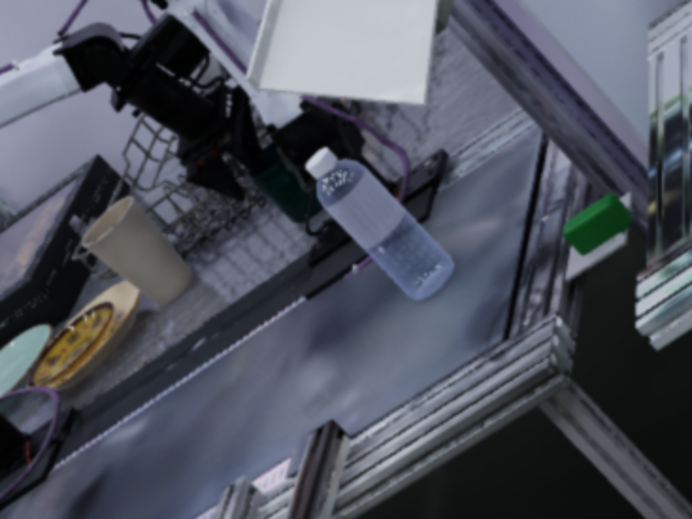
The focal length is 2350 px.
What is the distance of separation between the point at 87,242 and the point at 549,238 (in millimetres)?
904

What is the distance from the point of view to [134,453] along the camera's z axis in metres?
2.66

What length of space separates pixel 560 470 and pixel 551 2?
60.20 inches

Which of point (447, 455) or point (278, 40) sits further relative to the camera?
point (447, 455)

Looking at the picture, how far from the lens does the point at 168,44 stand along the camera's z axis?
9.070 feet

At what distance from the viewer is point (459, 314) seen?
2276 millimetres

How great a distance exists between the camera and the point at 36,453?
2883 millimetres

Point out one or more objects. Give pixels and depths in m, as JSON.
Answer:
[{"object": "water bottle", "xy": [342, 189], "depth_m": 2.313}, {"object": "metal wire dish rack", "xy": [229, 159], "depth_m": 2.952}, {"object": "beige cup", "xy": [127, 236], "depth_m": 2.950}]

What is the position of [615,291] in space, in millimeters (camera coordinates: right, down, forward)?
(461, 55, 4010)

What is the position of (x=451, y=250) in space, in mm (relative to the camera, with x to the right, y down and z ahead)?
(109, -10, 2418)

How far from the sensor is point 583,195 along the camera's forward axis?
230.1 centimetres

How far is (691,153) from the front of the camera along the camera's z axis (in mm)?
2155

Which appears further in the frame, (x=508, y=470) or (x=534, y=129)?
(x=508, y=470)

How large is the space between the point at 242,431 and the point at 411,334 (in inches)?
9.74

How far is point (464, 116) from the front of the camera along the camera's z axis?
271.6 centimetres

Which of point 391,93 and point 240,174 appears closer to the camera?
point 391,93

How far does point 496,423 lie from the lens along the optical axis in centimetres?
209.6

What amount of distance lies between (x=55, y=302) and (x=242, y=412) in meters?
0.84
